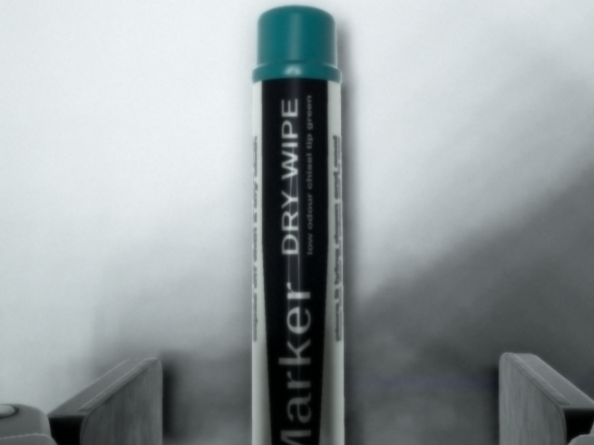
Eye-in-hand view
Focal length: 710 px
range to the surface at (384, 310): 134 millimetres
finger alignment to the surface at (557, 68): 43 millimetres to the right, then 63 millimetres up
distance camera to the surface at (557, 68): 135 millimetres
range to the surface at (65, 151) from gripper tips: 69 millimetres
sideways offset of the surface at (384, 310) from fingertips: 10 millimetres to the right
